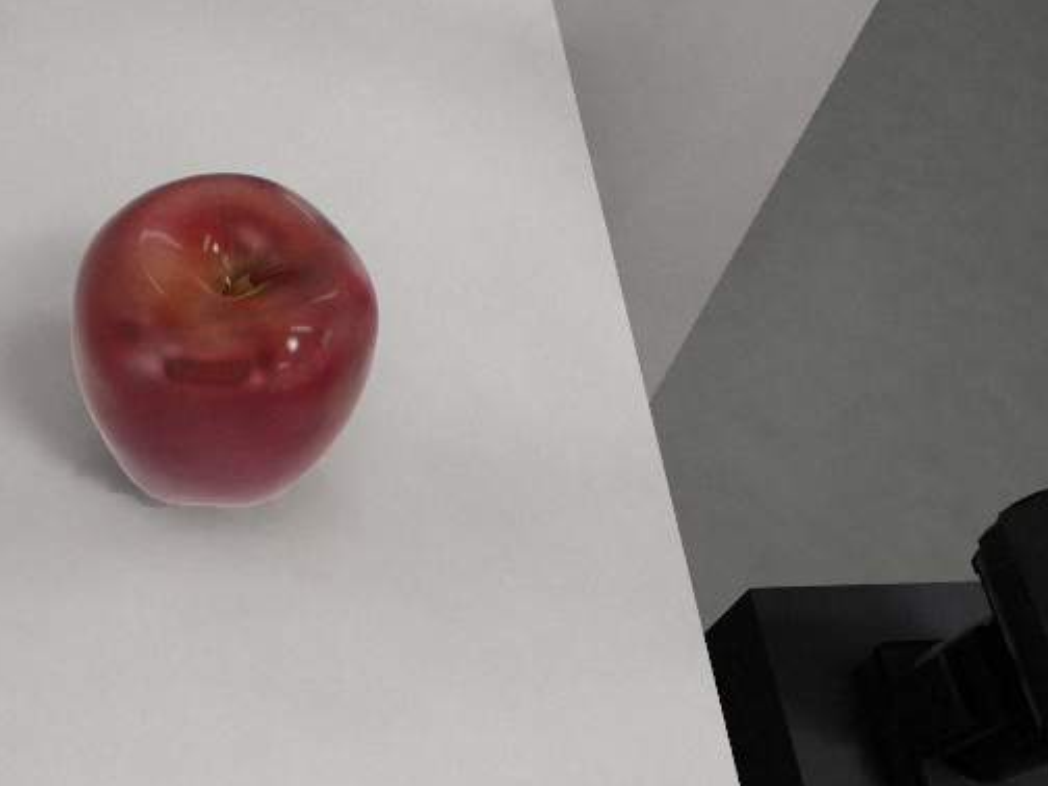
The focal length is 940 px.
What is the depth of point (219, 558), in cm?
26.3
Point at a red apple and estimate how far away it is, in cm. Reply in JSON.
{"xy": [165, 327], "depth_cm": 20.5}
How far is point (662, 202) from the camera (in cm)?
65.9
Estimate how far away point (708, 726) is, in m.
0.27
